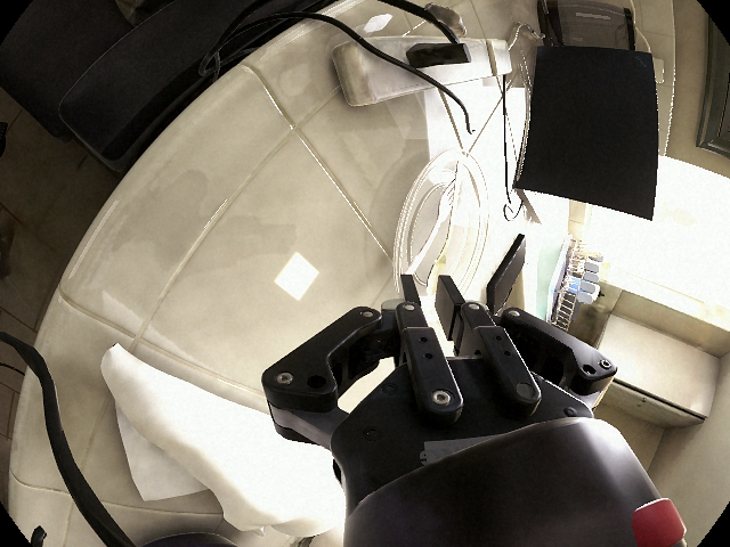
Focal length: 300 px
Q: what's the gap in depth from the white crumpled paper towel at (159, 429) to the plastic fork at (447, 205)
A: roughly 0.184 m
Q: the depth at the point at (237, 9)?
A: roughly 0.327 m
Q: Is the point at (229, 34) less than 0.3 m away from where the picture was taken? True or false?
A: true
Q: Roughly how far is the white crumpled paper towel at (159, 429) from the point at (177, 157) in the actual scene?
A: roughly 0.135 m
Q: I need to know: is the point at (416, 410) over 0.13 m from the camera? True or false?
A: false
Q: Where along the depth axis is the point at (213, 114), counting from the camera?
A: roughly 0.121 m
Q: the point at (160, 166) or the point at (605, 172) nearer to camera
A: the point at (160, 166)
